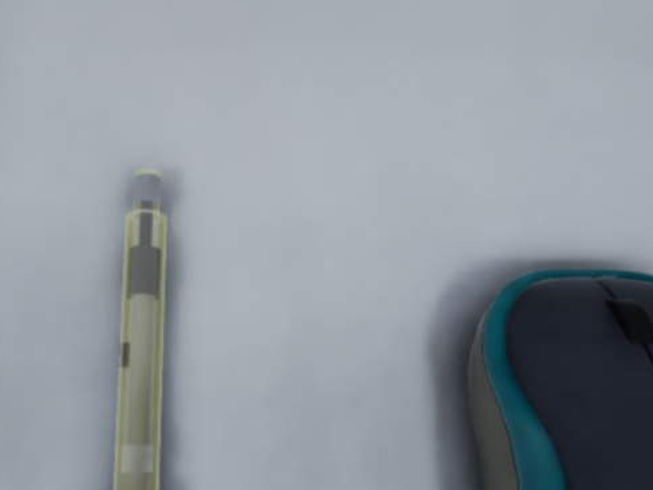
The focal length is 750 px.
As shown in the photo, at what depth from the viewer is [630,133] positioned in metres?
0.213

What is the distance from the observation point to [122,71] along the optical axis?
0.194 m

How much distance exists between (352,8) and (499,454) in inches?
4.80

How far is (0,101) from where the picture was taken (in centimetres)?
18.5

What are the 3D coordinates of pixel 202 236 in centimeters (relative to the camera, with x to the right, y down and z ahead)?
(-3.1, -0.2, 18.2)

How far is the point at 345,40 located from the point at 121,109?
2.46 inches

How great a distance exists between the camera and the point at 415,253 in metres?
0.190

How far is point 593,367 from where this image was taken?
0.157 m

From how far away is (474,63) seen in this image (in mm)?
212

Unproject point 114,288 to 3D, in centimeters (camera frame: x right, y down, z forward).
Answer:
(-5.0, 1.0, 17.3)

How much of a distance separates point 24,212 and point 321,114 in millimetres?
79

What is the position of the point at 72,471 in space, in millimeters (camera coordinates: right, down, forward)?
(-56, 50, 157)

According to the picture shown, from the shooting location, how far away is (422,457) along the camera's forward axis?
0.173 metres

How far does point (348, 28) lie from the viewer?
210 mm

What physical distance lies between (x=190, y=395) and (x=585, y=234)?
105 millimetres

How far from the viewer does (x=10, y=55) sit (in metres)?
0.190
